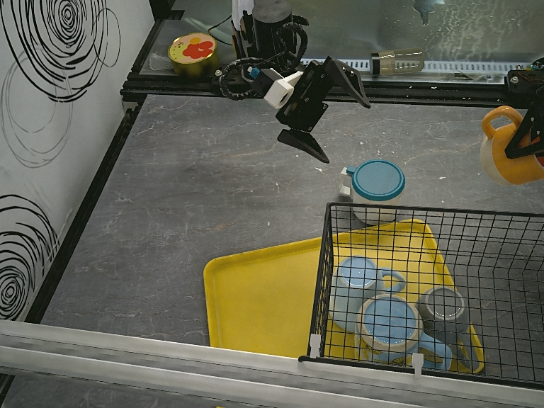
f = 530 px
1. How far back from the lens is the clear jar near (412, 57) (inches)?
42.5
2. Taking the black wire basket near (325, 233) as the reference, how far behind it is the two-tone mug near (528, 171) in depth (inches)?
11.1
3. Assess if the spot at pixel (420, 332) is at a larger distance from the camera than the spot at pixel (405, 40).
no
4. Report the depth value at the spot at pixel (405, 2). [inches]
50.3
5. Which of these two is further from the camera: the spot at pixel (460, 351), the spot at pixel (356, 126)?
spot at pixel (356, 126)
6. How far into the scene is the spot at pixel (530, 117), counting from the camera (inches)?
26.7
